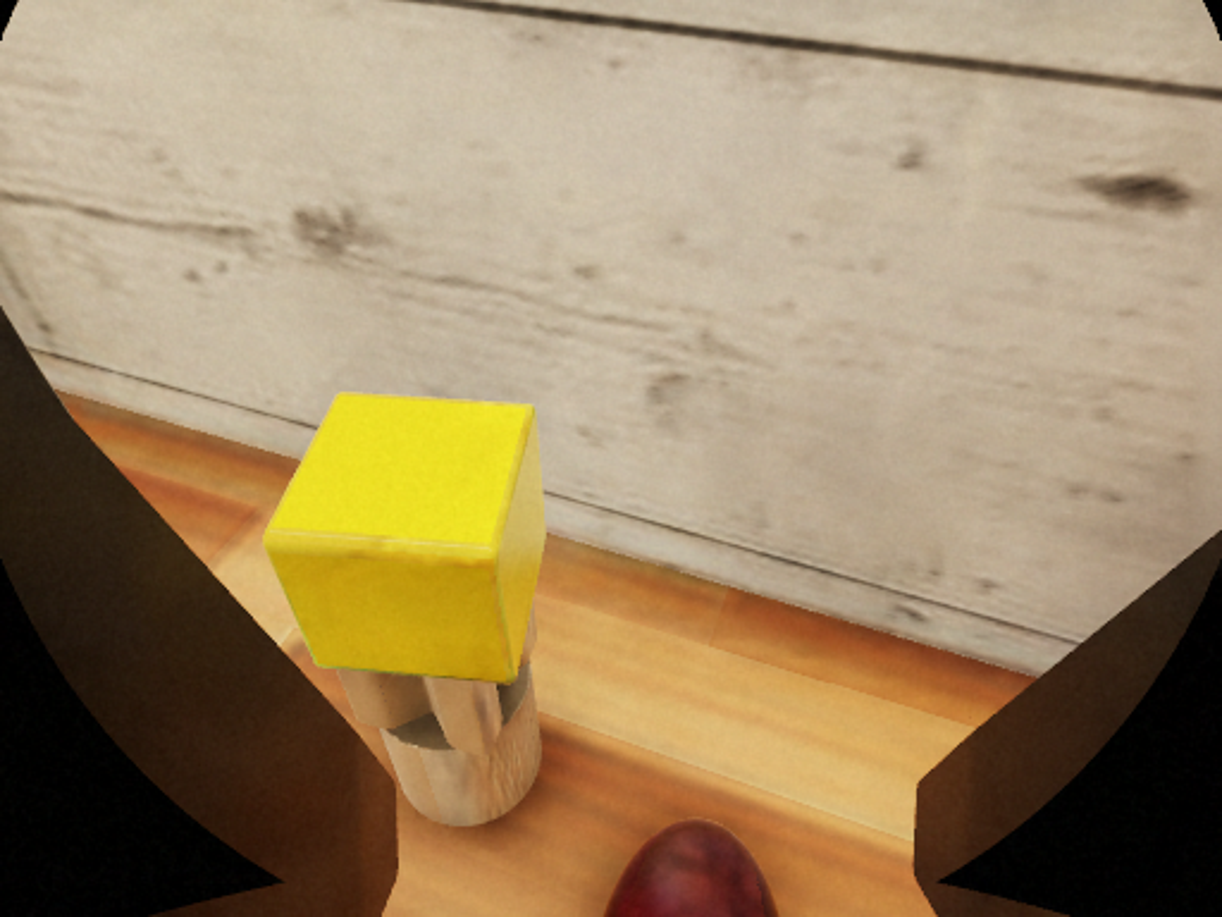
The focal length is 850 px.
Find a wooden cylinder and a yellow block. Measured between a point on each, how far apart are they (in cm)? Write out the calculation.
Wooden cylinder: at (457, 784), depth ≈ 14.8 cm
Yellow block: at (363, 526), depth ≈ 10.4 cm
Difference across the image ≈ 4.8 cm
Depth difference = 14.8 - 10.4 = 4.4 cm
Total distance = sqrt(difference across the image^2 + depth difference^2) = sqrt(4.8^2 + 4.4^2) = 6.5 cm
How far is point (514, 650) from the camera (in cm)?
11.7
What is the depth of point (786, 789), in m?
0.166
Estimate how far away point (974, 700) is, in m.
0.180
